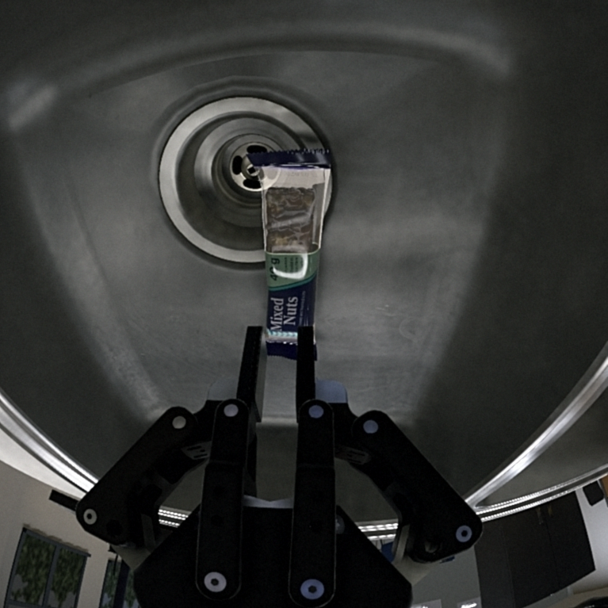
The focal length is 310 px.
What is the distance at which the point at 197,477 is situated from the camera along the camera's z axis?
0.296 metres

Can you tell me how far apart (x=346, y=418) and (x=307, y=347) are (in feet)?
0.110

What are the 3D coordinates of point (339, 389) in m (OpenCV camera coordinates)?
(0.013, 0.032, 0.112)

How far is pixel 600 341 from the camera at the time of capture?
9.4 centimetres

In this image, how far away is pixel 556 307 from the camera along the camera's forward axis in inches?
4.94

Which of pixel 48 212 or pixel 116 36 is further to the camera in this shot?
pixel 48 212

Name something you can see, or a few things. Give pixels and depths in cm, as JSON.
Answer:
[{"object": "granola bar", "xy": [301, 213], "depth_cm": 17.2}]

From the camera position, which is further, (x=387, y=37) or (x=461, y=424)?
(x=461, y=424)

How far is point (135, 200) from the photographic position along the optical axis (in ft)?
0.590

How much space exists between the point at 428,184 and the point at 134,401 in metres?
0.349

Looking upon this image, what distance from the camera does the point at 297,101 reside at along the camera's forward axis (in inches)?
5.69

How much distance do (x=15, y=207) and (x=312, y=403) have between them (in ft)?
0.774

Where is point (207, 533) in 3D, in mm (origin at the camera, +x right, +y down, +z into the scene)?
(-26, 62, 65)

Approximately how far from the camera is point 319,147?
0.163m

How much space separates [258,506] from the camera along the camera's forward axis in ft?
0.255

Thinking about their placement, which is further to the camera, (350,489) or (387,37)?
(350,489)

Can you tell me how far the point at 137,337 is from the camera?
25.7 cm

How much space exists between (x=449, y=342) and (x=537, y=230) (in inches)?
4.89
